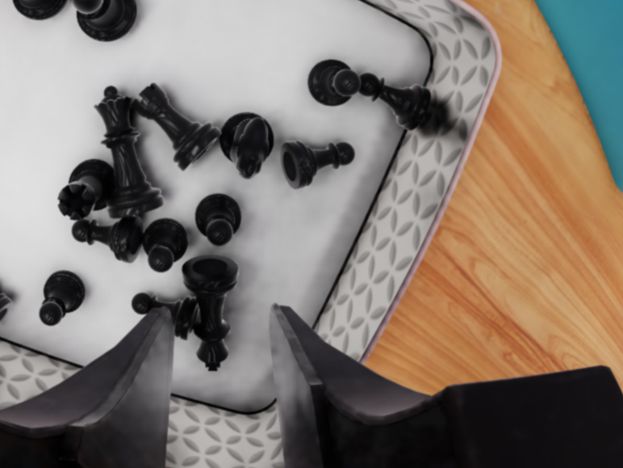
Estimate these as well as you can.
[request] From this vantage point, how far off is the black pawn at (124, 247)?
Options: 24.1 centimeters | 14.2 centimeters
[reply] 14.2 centimeters
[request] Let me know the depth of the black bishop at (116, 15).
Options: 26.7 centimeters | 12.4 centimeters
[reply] 12.4 centimeters
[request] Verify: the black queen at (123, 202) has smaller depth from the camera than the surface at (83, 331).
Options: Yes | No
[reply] Yes
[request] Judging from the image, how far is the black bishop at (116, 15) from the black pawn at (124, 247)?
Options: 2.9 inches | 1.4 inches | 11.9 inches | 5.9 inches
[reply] 2.9 inches
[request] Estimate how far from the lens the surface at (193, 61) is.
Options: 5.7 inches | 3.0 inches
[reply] 5.7 inches
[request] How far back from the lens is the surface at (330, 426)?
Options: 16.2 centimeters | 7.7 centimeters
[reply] 7.7 centimeters
